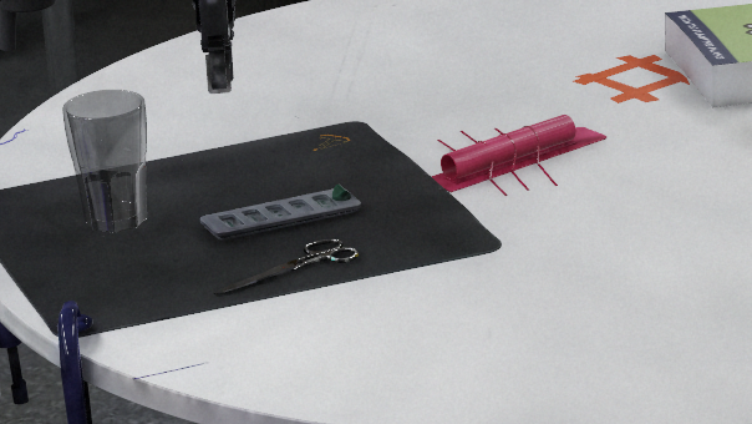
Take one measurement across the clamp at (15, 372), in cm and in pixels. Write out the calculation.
Actual span ≈ 5.8 cm
Endpoints: (12, 348), (21, 404)
Span in pixels = √((21 - 12)² + (404 - 348)²) = 57 px
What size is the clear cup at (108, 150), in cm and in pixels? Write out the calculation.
Actual span ≈ 13.7 cm
Endpoints: (101, 90), (119, 231)
Span in pixels = √((119 - 101)² + (231 - 90)²) = 142 px
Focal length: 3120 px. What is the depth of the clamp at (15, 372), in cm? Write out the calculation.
Distance = focal length × actual span / span in pixels = 3120 × 5.8 / 57 = 317.5 cm
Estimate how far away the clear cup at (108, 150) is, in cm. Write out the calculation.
Distance = focal length × actual span / span in pixels = 3120 × 13.7 / 142 = 301.0 cm
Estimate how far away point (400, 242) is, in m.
2.901
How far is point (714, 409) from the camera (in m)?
2.550
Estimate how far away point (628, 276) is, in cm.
280.4
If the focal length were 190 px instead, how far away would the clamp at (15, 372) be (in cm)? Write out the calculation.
Distance = focal length × actual span / span in pixels = 190 × 5.8 / 57 = 19.3 cm
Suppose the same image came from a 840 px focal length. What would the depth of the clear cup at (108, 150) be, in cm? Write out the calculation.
Distance = focal length × actual span / span in pixels = 840 × 13.7 / 142 = 81.0 cm
